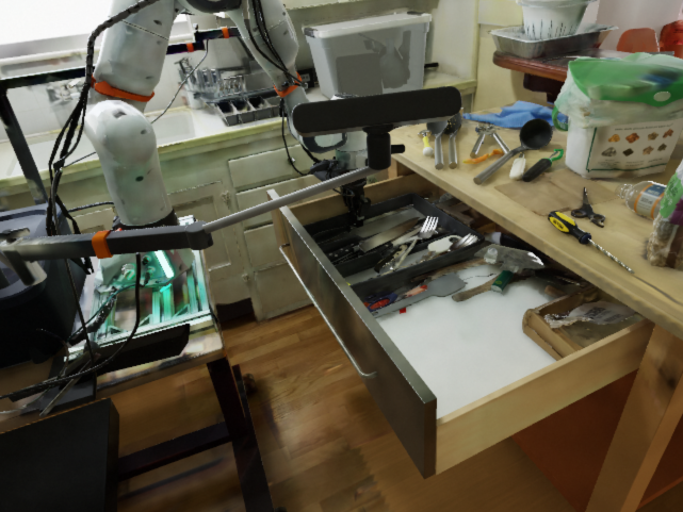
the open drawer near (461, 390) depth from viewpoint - 0.82 m
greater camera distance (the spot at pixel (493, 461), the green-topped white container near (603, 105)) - the spot at pixel (493, 461)
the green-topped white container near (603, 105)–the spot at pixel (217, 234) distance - 1.37 m
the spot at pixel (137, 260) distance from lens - 0.54 m
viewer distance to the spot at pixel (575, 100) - 0.96 m
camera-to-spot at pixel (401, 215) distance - 1.35 m
